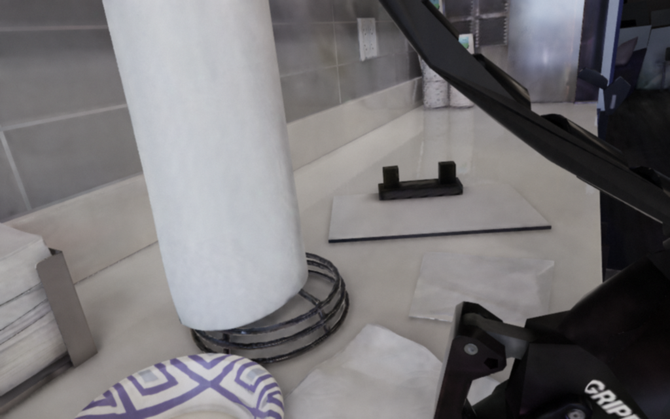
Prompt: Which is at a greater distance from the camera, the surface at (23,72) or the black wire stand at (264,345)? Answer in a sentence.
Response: The surface at (23,72), it's more distant.

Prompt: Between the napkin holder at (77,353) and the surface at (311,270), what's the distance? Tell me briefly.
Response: Looks like 25.0 centimeters.

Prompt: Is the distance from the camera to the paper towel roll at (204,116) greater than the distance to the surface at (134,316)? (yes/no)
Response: No

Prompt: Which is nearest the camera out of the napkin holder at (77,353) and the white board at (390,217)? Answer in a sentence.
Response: The napkin holder is closer.

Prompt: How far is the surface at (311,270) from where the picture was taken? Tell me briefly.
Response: Roughly 52.3 centimeters.

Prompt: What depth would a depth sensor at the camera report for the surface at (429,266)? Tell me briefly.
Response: 51.3 centimeters or so.

